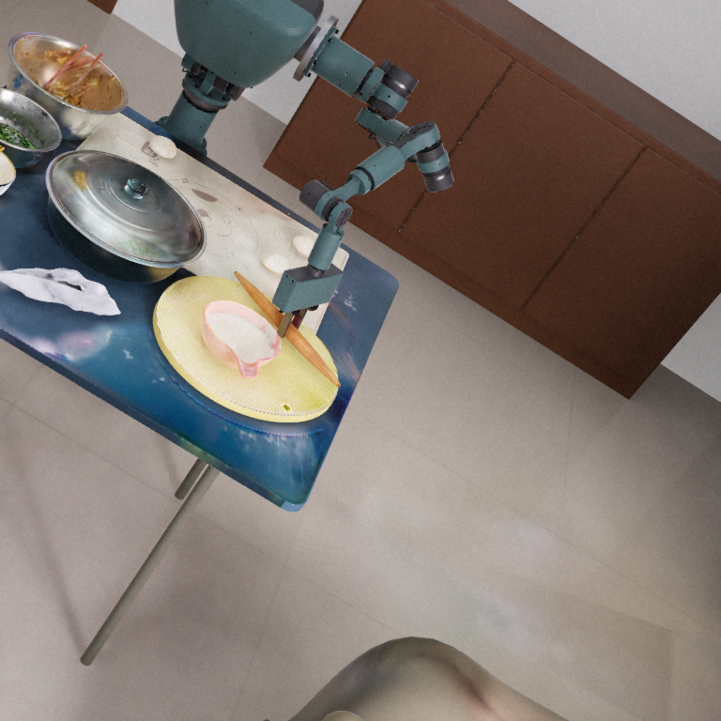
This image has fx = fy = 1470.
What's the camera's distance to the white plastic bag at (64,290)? Approximately 2.68 m.
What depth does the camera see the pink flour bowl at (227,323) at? I'd say 2.90 m.
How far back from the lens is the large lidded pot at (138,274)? Around 2.88 m.
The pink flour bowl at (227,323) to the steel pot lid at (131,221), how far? roughly 0.27 m
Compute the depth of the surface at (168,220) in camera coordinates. Maybe 2.92 m.
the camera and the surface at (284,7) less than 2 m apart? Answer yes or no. No.
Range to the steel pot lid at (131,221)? It's about 2.86 m away.
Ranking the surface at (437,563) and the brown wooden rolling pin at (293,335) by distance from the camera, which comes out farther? I think the surface at (437,563).
